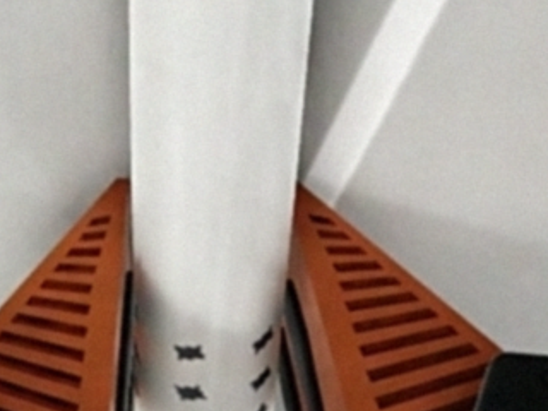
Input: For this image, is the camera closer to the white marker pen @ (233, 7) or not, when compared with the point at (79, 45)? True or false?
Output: True.
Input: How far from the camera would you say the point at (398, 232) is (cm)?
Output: The camera is 12.5 centimetres from the point at (398, 232).
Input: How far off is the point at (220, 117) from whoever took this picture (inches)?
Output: Roughly 3.4 inches.
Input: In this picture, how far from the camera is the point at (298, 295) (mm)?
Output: It's roughly 108 millimetres from the lens.
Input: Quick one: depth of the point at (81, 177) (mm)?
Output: I'd estimate 114 millimetres.
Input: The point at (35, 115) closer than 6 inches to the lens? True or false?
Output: True.
